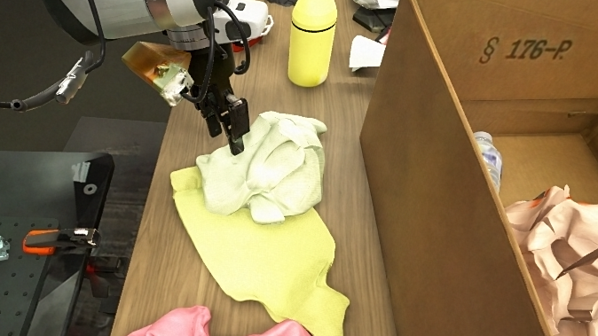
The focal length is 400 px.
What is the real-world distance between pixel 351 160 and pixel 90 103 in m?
1.500

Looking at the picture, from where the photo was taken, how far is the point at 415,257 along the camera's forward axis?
1.522ft

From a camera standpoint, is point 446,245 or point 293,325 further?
point 293,325

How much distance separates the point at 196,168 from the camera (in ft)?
2.133

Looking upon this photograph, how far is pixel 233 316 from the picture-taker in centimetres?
50.2

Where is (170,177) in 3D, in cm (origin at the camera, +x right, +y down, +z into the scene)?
(-21.3, 1.7, 62.7)

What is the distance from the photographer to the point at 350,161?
27.26 inches

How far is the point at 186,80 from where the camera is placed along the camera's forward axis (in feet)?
1.500

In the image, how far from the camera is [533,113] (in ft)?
2.341

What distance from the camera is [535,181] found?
68.3 cm

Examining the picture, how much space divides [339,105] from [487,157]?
0.267 m

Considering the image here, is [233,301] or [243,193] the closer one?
[233,301]

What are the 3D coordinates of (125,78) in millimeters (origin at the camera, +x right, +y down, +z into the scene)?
(-845, -429, 1858)

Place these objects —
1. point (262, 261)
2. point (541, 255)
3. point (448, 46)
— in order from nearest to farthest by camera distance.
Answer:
1. point (541, 255)
2. point (262, 261)
3. point (448, 46)

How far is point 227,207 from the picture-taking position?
58.9cm

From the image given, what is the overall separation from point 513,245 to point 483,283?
0.048m

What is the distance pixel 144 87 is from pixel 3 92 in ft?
2.262
